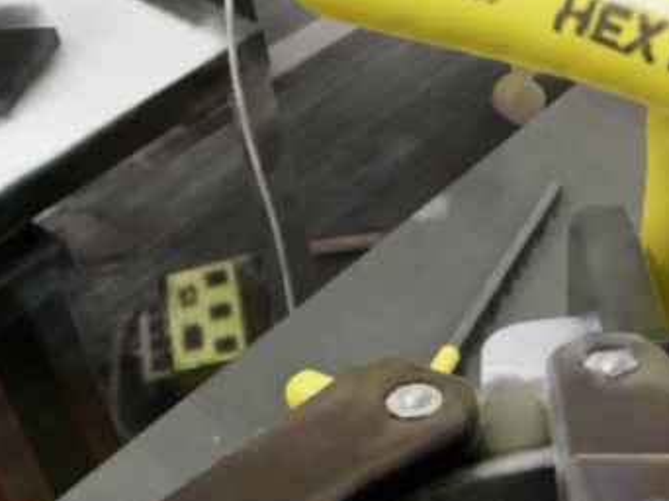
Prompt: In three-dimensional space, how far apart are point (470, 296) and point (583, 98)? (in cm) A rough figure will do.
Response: About 12 centimeters apart.

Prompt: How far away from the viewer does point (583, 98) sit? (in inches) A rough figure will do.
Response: Point (583, 98) sits about 20 inches away.

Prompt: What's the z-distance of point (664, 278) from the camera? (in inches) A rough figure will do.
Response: I'd estimate 6 inches.

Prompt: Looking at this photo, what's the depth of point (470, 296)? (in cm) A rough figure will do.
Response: 44 centimeters or so.

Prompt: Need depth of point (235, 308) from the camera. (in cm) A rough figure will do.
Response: It's 139 centimeters away.

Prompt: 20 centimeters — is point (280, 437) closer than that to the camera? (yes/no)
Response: Yes

